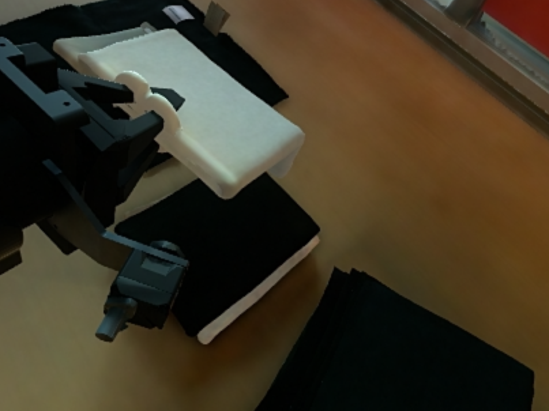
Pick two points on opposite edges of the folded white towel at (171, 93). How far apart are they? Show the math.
True size ~ 18.2 cm
Endpoints: (97, 35), (275, 176)
Size in pixels = sqrt((275 - 97)**2 + (176 - 35)**2) = 227 px
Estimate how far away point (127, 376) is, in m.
0.320
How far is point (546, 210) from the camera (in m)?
0.520
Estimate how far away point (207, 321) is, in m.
0.338
